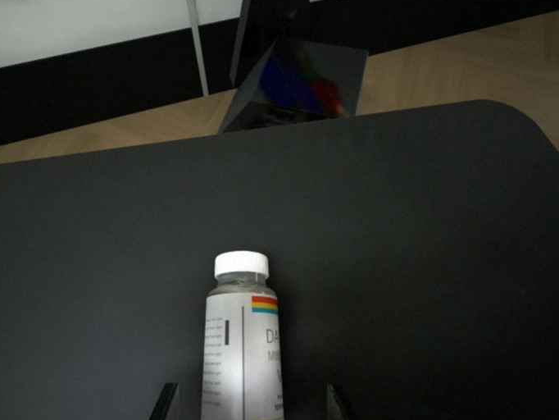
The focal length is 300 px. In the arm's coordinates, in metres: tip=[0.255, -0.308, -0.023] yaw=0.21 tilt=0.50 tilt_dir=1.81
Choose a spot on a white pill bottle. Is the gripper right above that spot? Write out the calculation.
White pill bottle: pixel (243, 327)
Going straight down, the gripper lands at: (252, 387)
Error right in the image ≈ -0.005 m
Error up in the image ≈ 0.031 m
Image right, in the arm's axes = (cos(yaw), sin(yaw)) = (cos(0.21), sin(0.21)) = (0.978, 0.208)
Image up, in the arm's axes = (-sin(yaw), cos(yaw)) = (-0.208, 0.978)
Move = error right × image right + error up × image up = -0.005 × (0.978, 0.208) + 0.031 × (-0.208, 0.978) = (-0.011, 0.029) m
Target = tip + move = (0.255, -0.308) + (-0.011, 0.029) = (0.244, -0.279) m
Length of the move = √((-0.011)² + 0.029²) = 0.031 m
Lined up (within 0.02 m)? 0.031 ≥ 0.02, so no
